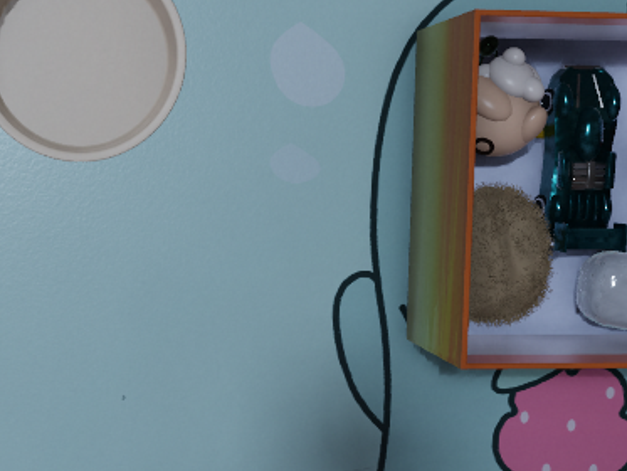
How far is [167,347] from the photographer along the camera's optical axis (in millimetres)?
453

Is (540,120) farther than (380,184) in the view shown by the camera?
No

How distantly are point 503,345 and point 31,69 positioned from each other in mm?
218

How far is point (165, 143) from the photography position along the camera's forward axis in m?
0.45

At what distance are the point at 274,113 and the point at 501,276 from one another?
110 mm

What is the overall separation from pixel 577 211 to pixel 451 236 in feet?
0.23

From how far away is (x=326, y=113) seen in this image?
0.46m

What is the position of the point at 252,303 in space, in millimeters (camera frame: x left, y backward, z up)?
(25, -459, -28)

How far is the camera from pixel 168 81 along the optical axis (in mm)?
457

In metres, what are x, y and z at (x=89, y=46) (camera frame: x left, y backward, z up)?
(0.091, -0.457, 0.077)

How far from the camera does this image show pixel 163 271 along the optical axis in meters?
0.45

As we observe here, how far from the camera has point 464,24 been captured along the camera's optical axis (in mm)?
408

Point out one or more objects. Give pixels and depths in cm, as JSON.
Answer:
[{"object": "brown fur pom pom", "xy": [510, 268], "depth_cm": 42.8}]

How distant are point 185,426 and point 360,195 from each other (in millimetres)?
118

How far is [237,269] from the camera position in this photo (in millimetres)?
457

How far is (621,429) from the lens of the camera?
495mm
